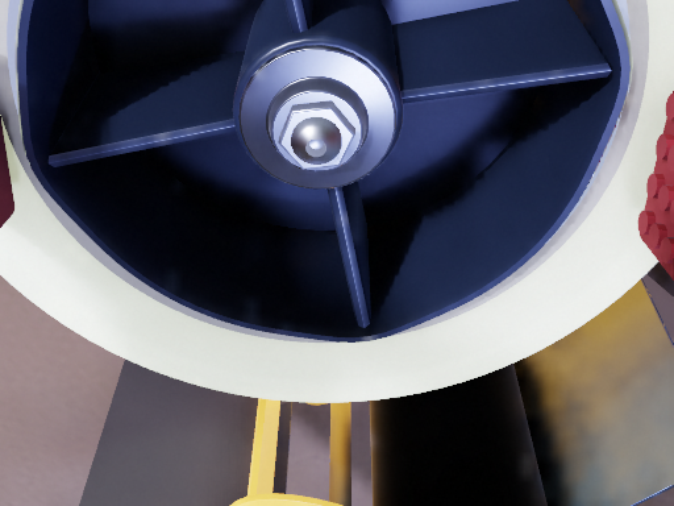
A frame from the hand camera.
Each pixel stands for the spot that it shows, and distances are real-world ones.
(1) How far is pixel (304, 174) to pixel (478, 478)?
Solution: 3.0 inches
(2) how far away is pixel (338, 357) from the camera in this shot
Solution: 4.9 inches
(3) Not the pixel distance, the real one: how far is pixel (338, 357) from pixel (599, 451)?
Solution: 2.4 inches
